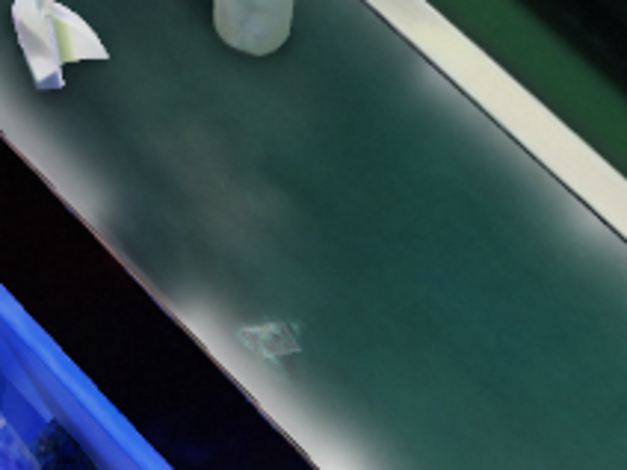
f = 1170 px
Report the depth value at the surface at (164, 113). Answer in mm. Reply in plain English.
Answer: The z-distance from the camera to the surface at (164, 113) is 1115mm.
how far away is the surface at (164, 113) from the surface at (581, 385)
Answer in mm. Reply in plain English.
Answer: The distance from the surface at (581, 385) to the surface at (164, 113) is 461mm.
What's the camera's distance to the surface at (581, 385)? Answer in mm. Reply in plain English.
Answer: The estimated depth of the surface at (581, 385) from the camera is 1055mm.
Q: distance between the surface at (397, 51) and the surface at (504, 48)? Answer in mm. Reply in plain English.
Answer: As the crow flies, the surface at (397, 51) to the surface at (504, 48) is 110mm.
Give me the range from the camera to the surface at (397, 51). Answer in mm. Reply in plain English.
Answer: Looking through the camera, the surface at (397, 51) is about 1161mm away.
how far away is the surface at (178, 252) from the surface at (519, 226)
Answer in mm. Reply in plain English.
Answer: Straight-line distance, the surface at (519, 226) to the surface at (178, 252): 319mm.
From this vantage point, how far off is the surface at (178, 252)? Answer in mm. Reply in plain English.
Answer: The photo places the surface at (178, 252) at a depth of 1067mm.
